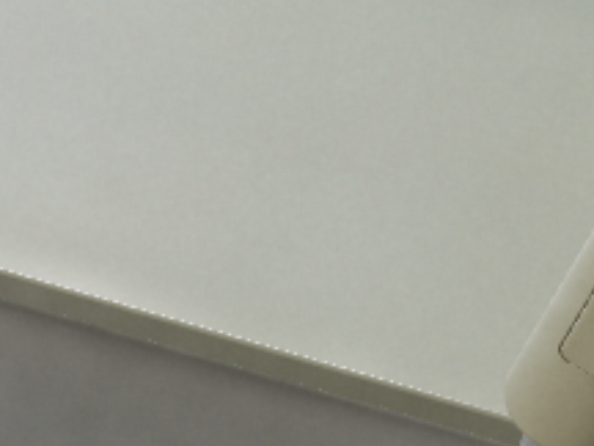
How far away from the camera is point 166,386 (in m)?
1.325

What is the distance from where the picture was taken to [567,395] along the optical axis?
0.974 meters

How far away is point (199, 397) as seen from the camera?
132.5cm

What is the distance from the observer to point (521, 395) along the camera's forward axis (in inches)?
38.74

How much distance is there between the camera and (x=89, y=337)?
131.3cm

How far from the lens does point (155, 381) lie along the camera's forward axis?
4.344 feet

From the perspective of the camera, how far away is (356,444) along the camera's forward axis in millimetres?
1320
